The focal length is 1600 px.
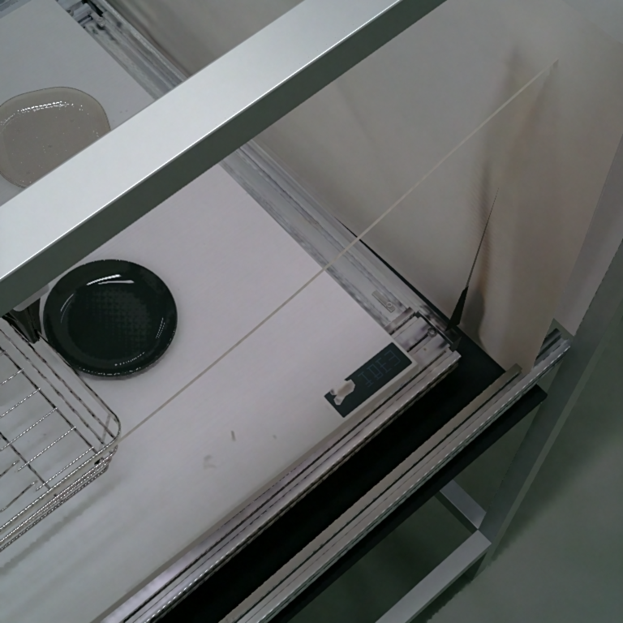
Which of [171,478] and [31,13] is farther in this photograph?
[31,13]

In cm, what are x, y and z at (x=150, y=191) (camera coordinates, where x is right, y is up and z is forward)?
(-7.2, 5.3, 71.6)

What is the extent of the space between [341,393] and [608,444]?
98.5 cm

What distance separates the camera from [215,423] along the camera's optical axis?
1.807m

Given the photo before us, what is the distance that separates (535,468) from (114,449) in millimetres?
749

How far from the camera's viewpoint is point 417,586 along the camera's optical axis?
92.84 inches

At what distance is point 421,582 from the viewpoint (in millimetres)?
2362

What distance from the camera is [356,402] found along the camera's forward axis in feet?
6.023

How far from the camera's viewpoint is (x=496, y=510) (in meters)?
2.320

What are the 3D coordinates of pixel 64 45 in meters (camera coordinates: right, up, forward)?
(-0.315, 0.338, 2.043)

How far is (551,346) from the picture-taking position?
191.2 centimetres

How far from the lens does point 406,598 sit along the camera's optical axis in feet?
7.703

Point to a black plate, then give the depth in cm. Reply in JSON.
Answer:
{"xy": [84, 304], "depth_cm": 186.1}

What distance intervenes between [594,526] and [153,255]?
105.3cm

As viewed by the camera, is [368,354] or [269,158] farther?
[269,158]

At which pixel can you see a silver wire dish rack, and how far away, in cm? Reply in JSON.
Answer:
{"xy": [111, 414], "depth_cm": 161.6}

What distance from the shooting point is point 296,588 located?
172.8 centimetres

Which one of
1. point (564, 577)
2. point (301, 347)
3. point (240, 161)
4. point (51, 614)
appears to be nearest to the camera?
point (51, 614)

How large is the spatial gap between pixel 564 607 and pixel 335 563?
832mm
